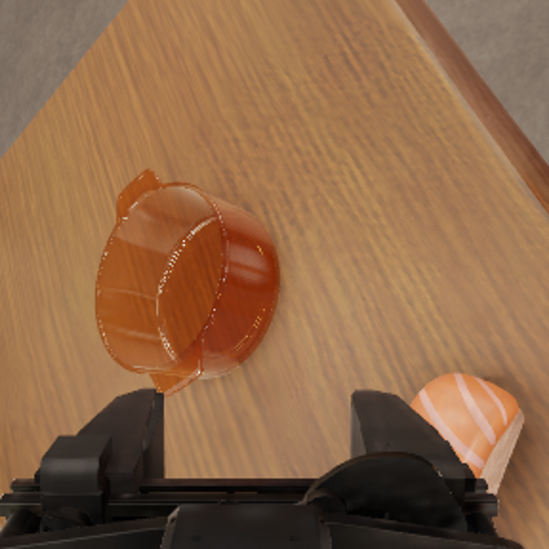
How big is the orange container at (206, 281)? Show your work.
Real span ≈ 8.0 cm
Edges: (150, 378), (218, 198)
Span in pixels = sqrt((218 - 150)^2 + (378 - 198)^2) = 192 px
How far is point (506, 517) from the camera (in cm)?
23.8
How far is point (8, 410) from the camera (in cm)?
44.4
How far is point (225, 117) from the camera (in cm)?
37.0
